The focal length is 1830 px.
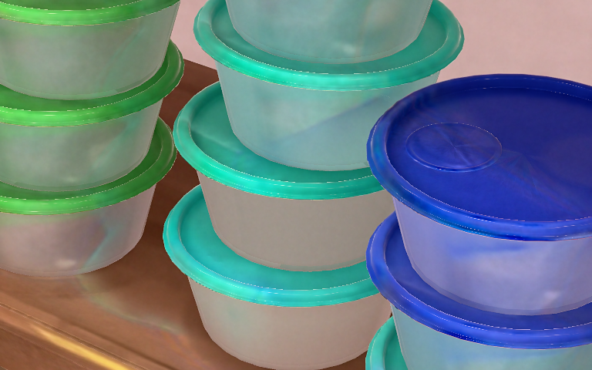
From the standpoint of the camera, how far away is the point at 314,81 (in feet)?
3.595

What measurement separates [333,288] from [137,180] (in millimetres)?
191

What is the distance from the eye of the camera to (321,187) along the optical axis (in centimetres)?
112.6

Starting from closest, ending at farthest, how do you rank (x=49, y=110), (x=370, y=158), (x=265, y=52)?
1. (x=370, y=158)
2. (x=265, y=52)
3. (x=49, y=110)

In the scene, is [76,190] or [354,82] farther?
[76,190]

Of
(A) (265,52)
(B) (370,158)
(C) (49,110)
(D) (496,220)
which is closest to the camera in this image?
(D) (496,220)

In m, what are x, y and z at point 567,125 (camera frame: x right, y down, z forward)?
(0.159, -0.035, 1.070)

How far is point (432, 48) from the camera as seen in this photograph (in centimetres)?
115.1

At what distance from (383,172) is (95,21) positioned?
0.269 meters

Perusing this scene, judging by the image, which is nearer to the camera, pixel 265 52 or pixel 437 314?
pixel 437 314

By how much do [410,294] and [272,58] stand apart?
0.188 metres

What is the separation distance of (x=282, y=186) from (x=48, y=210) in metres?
0.201

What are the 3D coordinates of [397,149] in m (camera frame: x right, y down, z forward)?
(0.058, -0.020, 1.044)

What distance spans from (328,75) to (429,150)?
0.300 feet

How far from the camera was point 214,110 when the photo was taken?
4.016ft

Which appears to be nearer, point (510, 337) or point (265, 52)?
point (510, 337)

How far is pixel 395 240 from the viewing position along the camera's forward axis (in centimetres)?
109.1

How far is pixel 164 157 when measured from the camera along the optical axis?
1.305m

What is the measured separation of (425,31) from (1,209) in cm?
31.6

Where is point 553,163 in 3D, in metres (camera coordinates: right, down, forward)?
(0.146, -0.012, 1.032)

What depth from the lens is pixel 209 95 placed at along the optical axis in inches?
48.57

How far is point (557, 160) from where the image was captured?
1.035 m

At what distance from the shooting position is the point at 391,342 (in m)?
1.122
